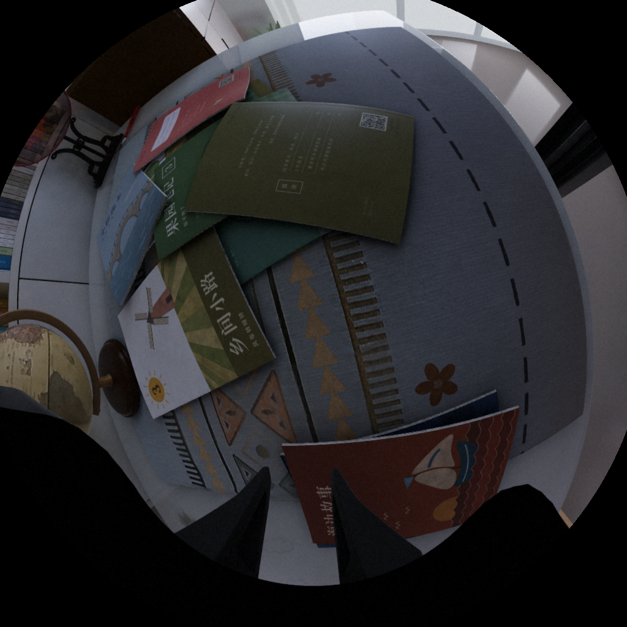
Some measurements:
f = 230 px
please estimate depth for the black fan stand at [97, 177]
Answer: 30.5cm.
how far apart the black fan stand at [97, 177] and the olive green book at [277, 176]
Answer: 53.5cm.
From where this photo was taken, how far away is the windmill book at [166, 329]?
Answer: 24.1cm.
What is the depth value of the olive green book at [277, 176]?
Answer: 19.3cm.
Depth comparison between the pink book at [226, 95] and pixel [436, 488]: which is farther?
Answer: The pink book at [226, 95].
